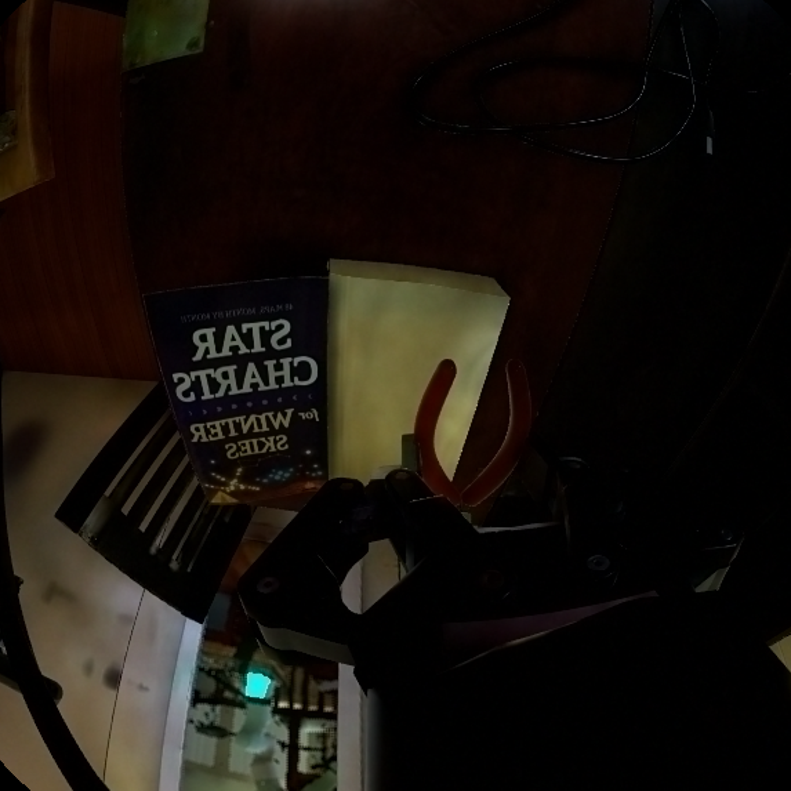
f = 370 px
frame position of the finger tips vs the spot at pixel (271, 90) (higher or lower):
lower
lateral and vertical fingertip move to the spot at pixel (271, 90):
left: 10.5 cm, up: 19.6 cm
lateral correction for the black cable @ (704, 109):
right
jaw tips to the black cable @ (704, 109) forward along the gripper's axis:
2.0 cm
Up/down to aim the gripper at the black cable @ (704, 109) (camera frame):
up
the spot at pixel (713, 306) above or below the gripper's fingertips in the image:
above
